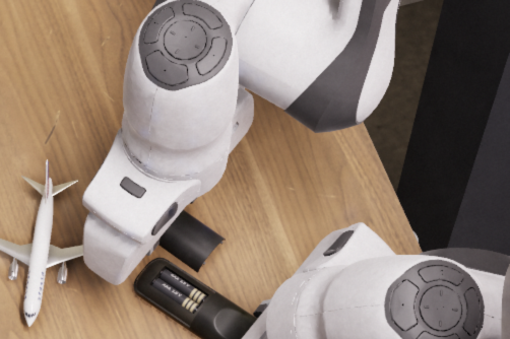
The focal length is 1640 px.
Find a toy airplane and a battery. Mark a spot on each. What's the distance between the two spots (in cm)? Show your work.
Toy airplane: at (48, 254), depth ≈ 144.5 cm
Battery: at (176, 285), depth ≈ 142.2 cm
Offset in the image plane ≈ 11.5 cm
Depth offset = 144.5 − 142.2 = 2.3 cm
Distance = √(offset in the image plane² + depth offset²) = √(11.5² + 2.3²) = 11.7 cm
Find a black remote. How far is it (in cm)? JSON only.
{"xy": [229, 323], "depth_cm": 140.2}
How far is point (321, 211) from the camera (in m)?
1.472
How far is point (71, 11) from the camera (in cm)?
158.4
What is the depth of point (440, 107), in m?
1.993
